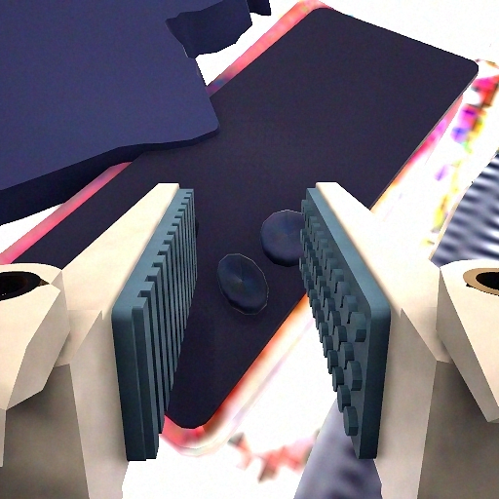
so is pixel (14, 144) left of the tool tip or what yep
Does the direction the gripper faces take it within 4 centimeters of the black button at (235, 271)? yep
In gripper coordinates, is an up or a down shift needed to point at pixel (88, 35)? up
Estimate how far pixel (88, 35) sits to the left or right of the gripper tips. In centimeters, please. left: 5.1
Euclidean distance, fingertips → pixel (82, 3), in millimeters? 118
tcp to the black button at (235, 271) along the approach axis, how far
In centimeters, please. 1.5
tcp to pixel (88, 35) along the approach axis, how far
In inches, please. 3.2
